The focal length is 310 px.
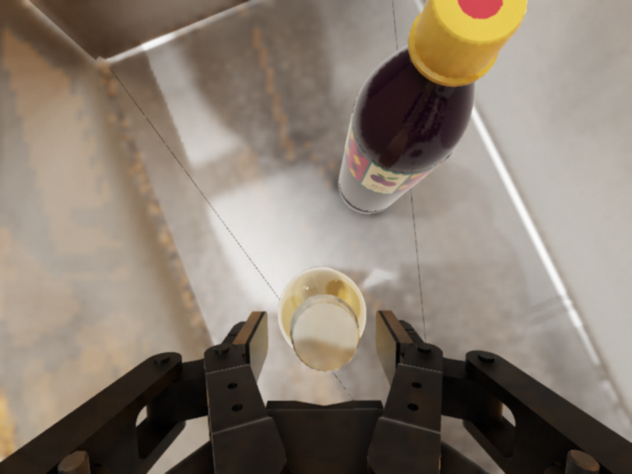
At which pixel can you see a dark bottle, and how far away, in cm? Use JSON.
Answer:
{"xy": [399, 145], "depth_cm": 14.9}

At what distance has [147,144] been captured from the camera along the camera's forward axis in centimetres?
33.6

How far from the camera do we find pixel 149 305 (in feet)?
0.835

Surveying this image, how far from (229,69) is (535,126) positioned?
314 mm

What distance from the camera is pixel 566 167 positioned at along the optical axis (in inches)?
10.21

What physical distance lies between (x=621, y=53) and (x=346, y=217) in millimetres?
229

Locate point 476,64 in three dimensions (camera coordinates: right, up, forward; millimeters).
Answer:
(54, 58, 104)

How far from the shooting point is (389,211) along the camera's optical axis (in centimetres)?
32.8

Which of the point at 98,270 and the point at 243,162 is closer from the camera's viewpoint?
the point at 98,270

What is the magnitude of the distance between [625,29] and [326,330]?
25.1 cm

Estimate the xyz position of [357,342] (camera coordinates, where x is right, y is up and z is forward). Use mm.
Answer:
(18, -46, 132)

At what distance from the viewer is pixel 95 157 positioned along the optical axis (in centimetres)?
26.8

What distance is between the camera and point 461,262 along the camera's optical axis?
1.056 feet

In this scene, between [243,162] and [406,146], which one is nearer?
[406,146]

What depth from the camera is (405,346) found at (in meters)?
0.114

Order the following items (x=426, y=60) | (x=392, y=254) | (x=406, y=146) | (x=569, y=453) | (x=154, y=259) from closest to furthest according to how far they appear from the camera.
(x=569, y=453) < (x=426, y=60) < (x=406, y=146) < (x=154, y=259) < (x=392, y=254)

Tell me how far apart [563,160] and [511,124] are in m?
0.061

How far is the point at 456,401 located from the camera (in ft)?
0.326
